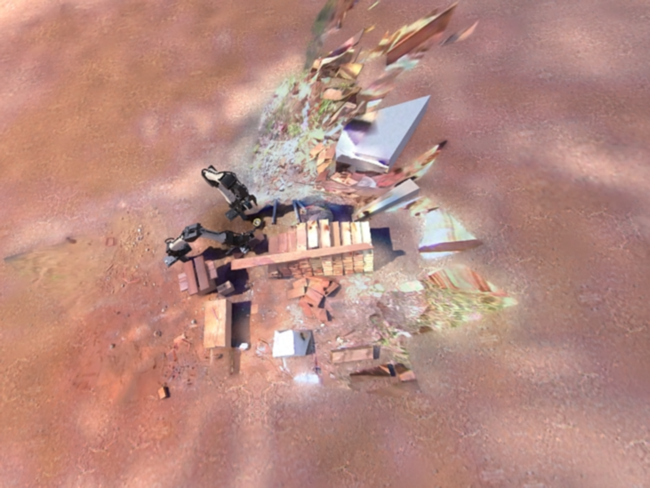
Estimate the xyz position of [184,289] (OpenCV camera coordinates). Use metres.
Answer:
(-0.971, 0.314, 2.130)

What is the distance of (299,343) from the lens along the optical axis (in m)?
2.01

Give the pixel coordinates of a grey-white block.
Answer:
[384, 140]

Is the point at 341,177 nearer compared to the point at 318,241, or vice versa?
the point at 318,241

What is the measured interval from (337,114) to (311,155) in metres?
0.48

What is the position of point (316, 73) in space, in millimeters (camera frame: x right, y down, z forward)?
(-77, -1636, 2946)

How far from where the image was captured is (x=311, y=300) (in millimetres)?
2133

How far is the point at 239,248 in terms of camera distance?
237.0 cm

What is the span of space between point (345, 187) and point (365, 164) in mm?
241

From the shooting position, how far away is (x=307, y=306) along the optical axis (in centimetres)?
214.3

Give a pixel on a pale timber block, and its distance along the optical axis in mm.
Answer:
(217, 339), 2013 mm

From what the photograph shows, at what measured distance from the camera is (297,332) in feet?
6.68

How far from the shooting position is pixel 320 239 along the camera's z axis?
2.09m

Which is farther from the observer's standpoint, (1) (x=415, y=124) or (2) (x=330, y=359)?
(1) (x=415, y=124)

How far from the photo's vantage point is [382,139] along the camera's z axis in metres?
2.41

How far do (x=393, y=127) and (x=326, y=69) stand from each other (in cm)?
107.6

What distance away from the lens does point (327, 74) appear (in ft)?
9.79

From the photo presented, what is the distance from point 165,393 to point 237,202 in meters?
1.34
